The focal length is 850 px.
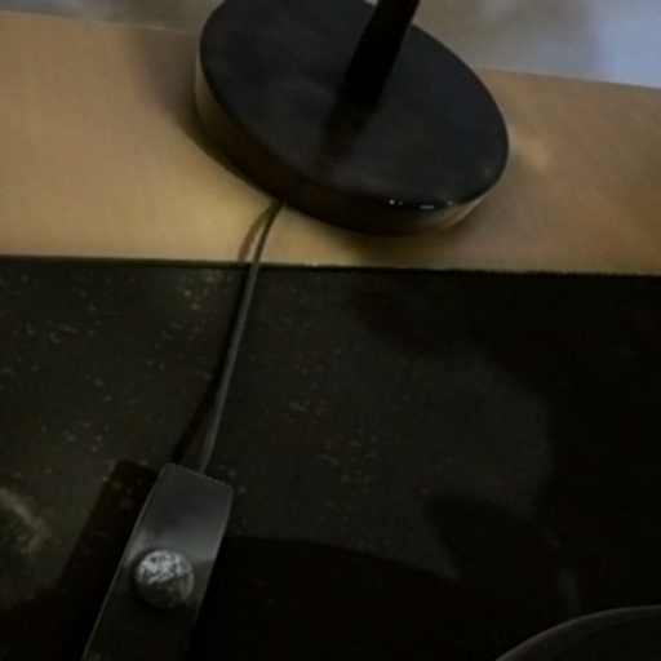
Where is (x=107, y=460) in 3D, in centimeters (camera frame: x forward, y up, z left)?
(20.4, -3.1, 5.3)

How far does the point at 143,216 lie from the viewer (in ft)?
0.860

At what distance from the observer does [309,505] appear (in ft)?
0.709

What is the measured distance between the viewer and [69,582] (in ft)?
0.601

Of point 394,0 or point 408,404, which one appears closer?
point 408,404

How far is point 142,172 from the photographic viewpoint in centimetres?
27.3

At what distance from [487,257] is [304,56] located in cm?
9.9

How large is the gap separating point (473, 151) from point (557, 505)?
13.3 centimetres

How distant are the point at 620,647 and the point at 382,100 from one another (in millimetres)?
226

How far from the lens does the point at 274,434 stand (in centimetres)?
22.6

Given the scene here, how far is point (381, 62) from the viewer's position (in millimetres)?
295

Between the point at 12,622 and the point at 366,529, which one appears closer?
the point at 12,622

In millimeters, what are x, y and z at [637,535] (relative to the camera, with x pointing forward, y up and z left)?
(249, -60, -90)

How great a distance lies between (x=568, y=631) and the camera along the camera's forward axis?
126 millimetres

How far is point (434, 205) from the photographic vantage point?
11.17 inches

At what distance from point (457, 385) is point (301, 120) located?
0.337 ft

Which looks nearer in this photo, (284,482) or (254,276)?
(284,482)
